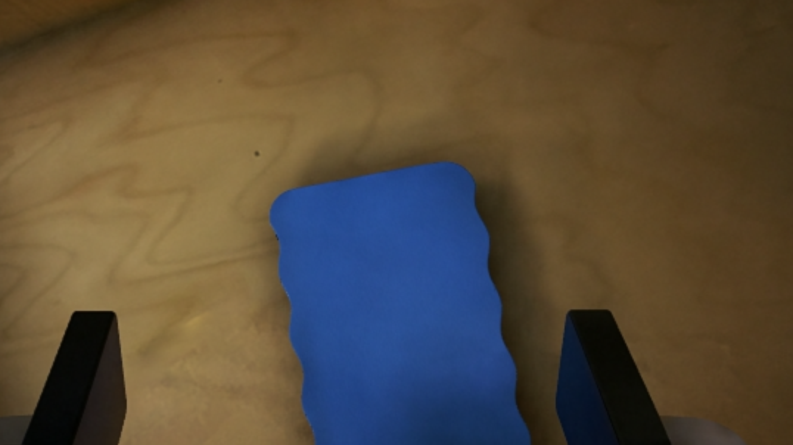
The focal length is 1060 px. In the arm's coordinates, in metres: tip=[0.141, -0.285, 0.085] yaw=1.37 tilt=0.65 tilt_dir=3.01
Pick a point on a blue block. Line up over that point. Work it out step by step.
Blue block: pixel (448, 419)
Spot straight below the gripper: (352, 347)
Offset right in the image ~ 0.023 m
Offset up in the image ~ -0.018 m
Image right, in the arm's axes = (cos(yaw), sin(yaw)) = (cos(1.37), sin(1.37)) = (0.199, 0.980)
Image up, in the arm's axes = (-sin(yaw), cos(yaw)) = (-0.980, 0.199)
Move = offset right * image right + offset up * image up = 0.023 * (0.199, 0.980) + (-0.018) * (-0.980, 0.199) = (0.022, 0.019) m
New position = tip + move = (0.141, -0.285) + (0.022, 0.019) = (0.163, -0.266) m
Distance to move = sqrt(0.022**2 + 0.019**2) = 0.029 m
Already lined up (within 0.02 m)? 0.029 >= 0.02, so no
